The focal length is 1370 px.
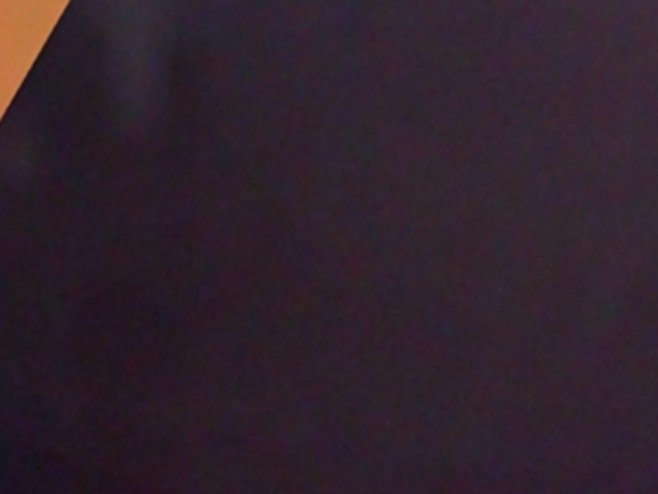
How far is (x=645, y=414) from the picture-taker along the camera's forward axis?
5.0 cm

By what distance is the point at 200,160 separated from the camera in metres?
0.046

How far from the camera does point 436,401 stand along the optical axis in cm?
5.0

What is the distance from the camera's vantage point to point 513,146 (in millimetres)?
45

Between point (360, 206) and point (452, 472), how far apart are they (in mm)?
12

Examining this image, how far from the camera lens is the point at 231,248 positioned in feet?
0.157

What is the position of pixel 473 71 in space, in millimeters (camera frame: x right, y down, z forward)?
(5, -5, 43)

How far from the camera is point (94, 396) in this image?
0.172 ft

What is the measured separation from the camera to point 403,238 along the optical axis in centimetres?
4.7

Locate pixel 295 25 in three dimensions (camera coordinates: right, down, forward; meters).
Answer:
(-0.001, -0.007, 0.043)

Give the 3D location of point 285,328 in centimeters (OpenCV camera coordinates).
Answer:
(-0.2, 0.3, 4.9)

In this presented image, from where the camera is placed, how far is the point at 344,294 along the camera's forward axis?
4.8 centimetres

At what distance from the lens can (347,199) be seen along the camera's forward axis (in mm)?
46
